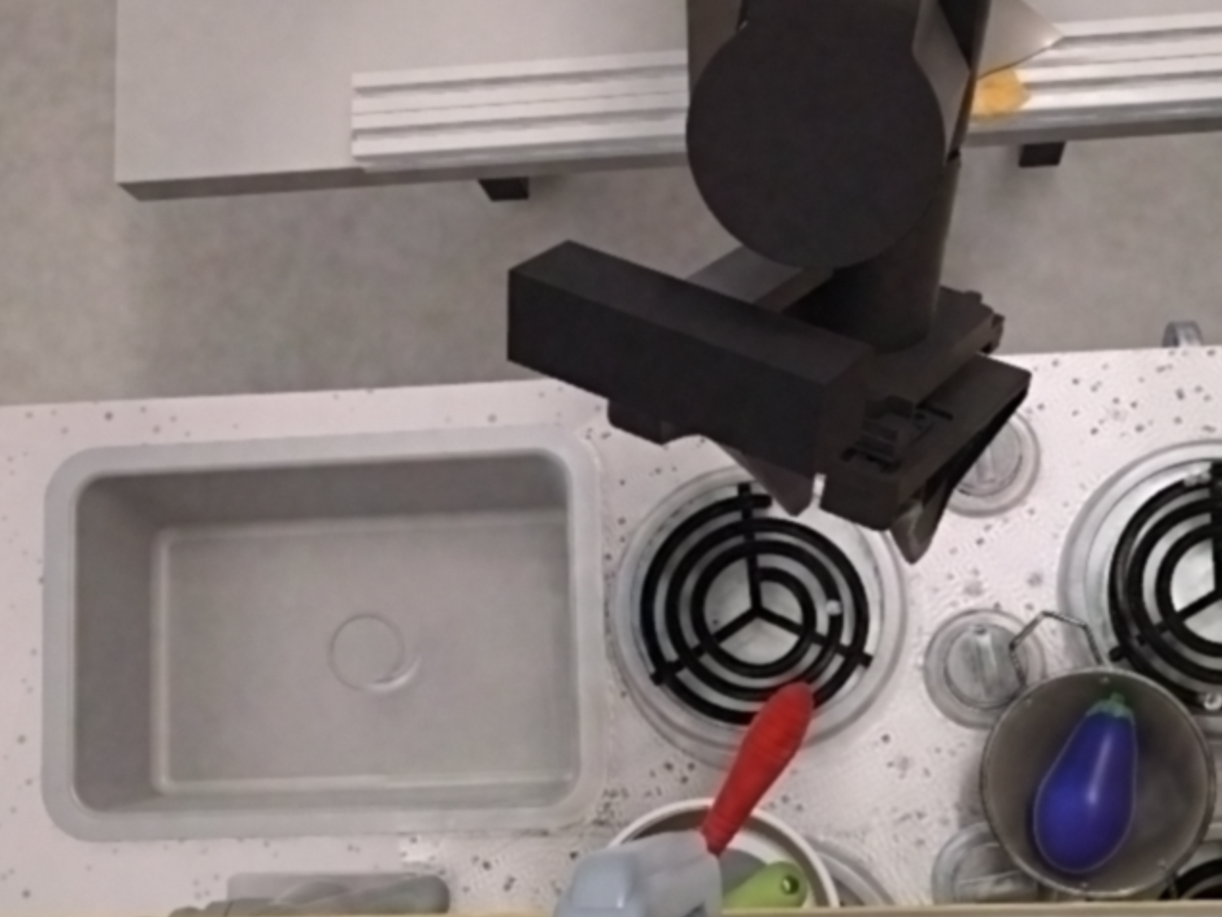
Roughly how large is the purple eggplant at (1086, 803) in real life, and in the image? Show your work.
Physical size ≈ 7.3 cm
Edge pixels: (1055, 866), (1132, 713)
Size in pixels = √((1132 - 1055)² + (866 - 713)²) = 171 px
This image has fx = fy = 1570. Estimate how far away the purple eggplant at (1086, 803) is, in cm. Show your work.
Depth = focal length × physical size / size in pixels = 1570 × 7.3 / 171 = 67.0 cm
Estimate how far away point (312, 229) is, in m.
1.399
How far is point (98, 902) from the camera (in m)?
0.729
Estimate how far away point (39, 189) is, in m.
1.428
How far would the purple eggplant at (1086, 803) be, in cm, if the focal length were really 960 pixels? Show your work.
Depth = focal length × physical size / size in pixels = 960 × 7.3 / 171 = 41.0 cm
